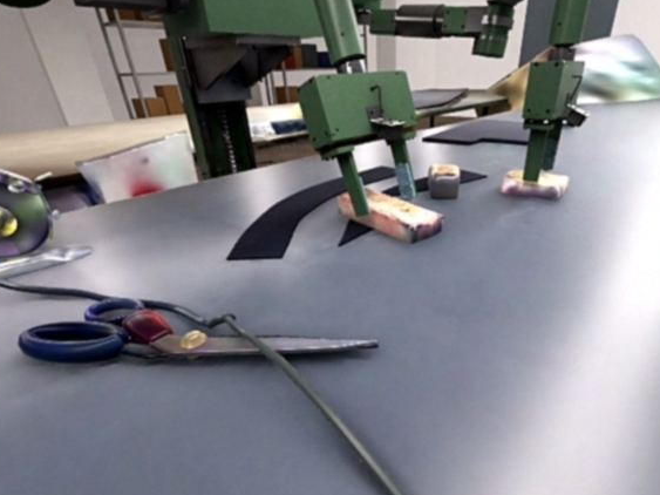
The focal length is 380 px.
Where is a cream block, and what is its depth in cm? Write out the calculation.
Position in the image: (558, 183)
Endpoints: (502, 180), (567, 189)
Size in the image = √((567 − 502)² + (189 − 180)²) = 66 px
Real size ≈ 10.4 cm
Depth = focal length × real size ÷ size in the image = 380 × 10.4 ÷ 66 = 59.9 cm
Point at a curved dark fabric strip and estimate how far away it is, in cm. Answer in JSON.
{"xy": [266, 242], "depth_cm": 48.0}
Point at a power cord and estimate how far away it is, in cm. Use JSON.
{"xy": [315, 398], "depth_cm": 22.9}
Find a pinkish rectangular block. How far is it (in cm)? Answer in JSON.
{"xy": [382, 217], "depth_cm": 49.2}
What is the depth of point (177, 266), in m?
0.43
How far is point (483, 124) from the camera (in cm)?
130.0
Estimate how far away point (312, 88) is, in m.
0.42
